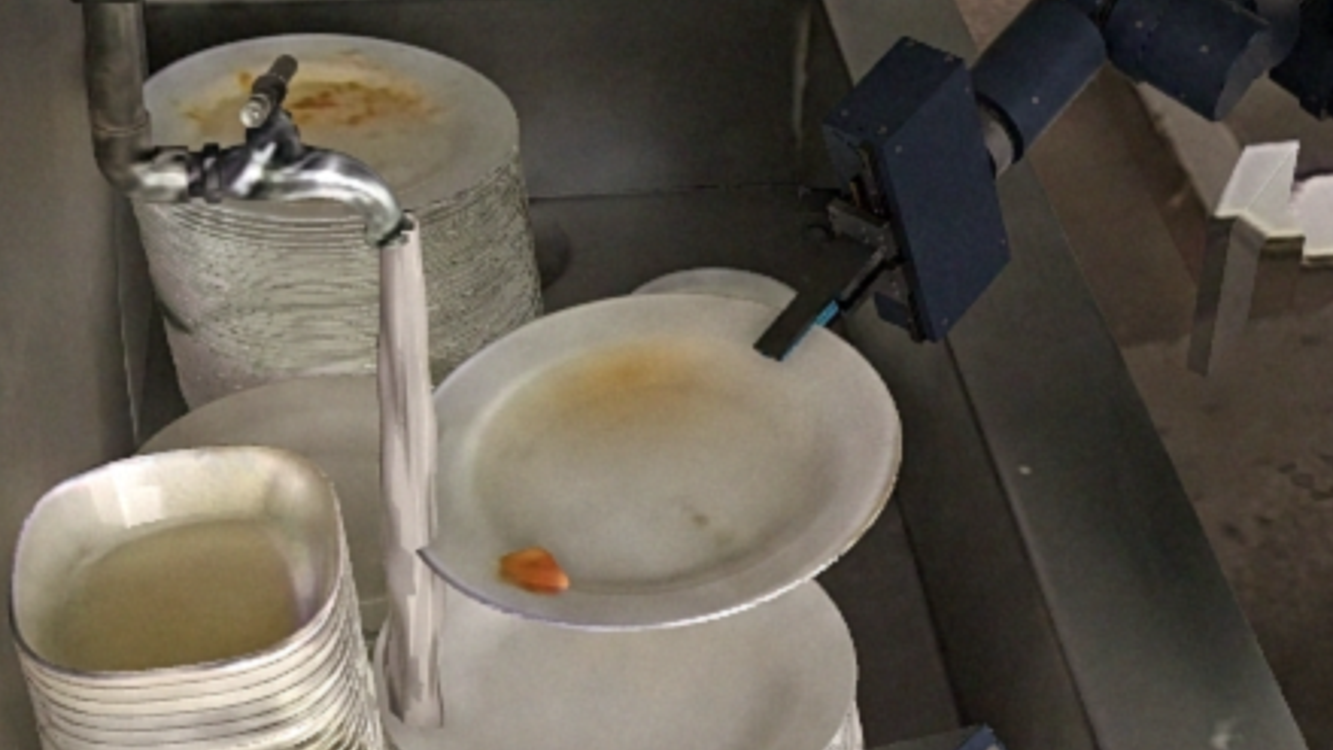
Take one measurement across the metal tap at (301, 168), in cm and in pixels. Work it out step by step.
Physical span ≈ 8.3 cm
Edges: (204, 142), (394, 194)
Apparent span = sqrt((394 - 204)^2 + (194 - 142)^2) = 197 px
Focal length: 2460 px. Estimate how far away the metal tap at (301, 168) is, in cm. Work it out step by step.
Depth = focal length * physical span / apparent span = 2460 * 8.3 / 197 = 103.6 cm
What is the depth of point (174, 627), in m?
1.003
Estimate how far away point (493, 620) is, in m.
1.320
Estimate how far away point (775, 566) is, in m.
1.163
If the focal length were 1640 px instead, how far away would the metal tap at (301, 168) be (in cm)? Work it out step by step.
Depth = focal length * physical span / apparent span = 1640 * 8.3 / 197 = 69.1 cm
